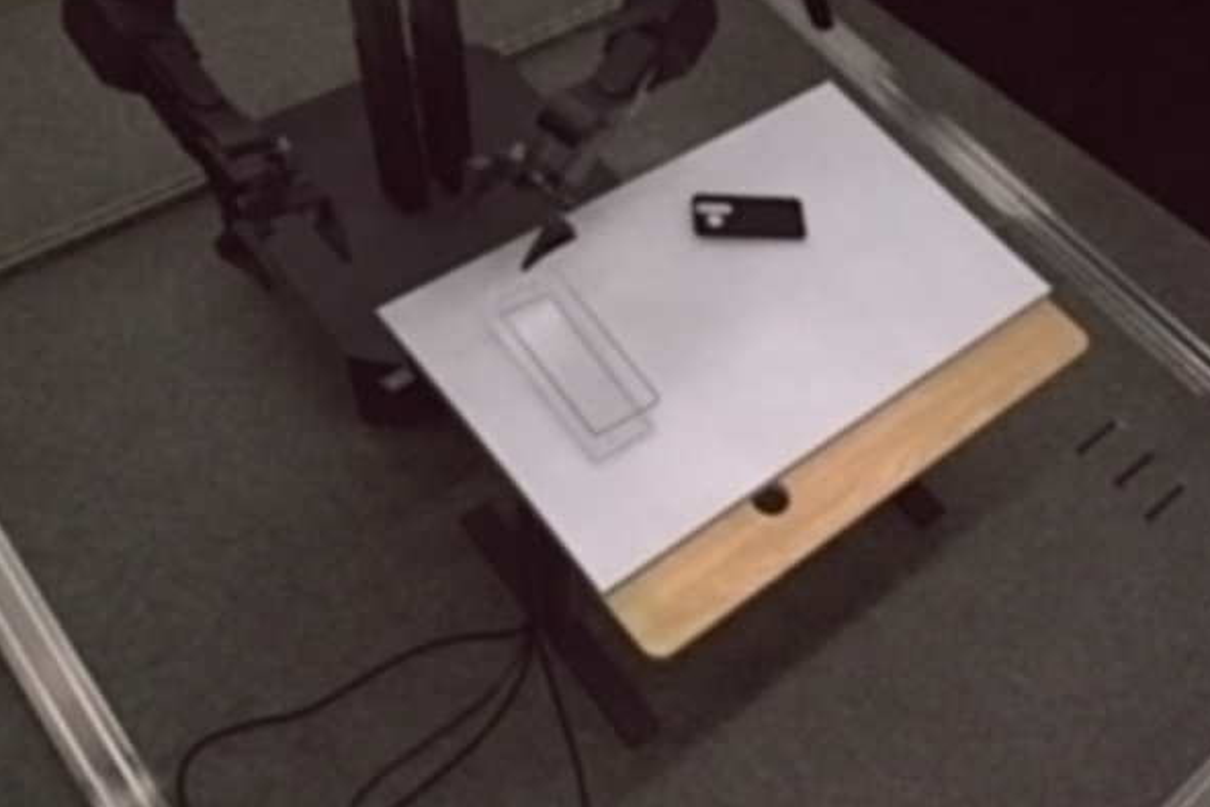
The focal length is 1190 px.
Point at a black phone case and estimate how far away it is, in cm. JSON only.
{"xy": [774, 226], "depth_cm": 171.8}
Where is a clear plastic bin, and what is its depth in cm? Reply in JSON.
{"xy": [609, 422], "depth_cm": 150.7}
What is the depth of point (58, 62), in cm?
253.0
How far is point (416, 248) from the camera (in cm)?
207.0
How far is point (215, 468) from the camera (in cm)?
207.8
